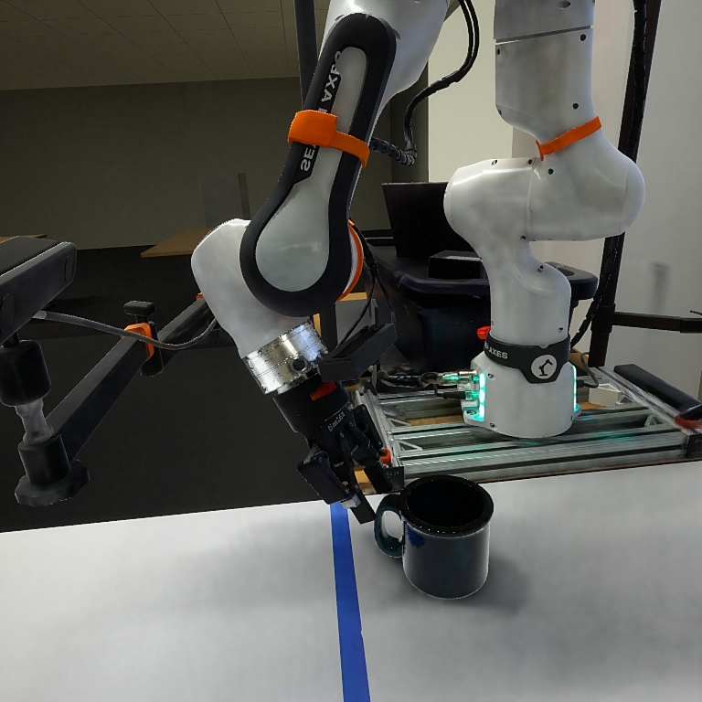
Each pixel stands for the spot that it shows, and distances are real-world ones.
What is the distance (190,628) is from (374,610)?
192 millimetres

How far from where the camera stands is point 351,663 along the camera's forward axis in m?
0.484

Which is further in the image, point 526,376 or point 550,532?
point 526,376

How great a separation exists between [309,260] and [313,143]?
0.096m

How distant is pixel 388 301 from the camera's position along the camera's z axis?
702mm

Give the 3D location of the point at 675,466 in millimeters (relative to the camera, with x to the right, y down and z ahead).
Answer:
(478, 171, 754)

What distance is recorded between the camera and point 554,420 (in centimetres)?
75.0

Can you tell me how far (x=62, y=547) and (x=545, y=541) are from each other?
0.610 m

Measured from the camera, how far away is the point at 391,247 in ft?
4.877

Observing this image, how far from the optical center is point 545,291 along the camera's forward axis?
27.12 inches

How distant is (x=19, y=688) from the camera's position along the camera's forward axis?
1.569 ft

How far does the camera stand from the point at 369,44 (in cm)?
41.7

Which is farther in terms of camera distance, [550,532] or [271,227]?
[550,532]

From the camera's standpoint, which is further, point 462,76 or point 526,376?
point 526,376

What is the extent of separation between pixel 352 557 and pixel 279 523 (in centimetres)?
11.9

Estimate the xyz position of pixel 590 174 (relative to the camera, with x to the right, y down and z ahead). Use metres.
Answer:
(0.288, -0.212, 0.614)

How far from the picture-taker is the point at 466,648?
1.614 feet
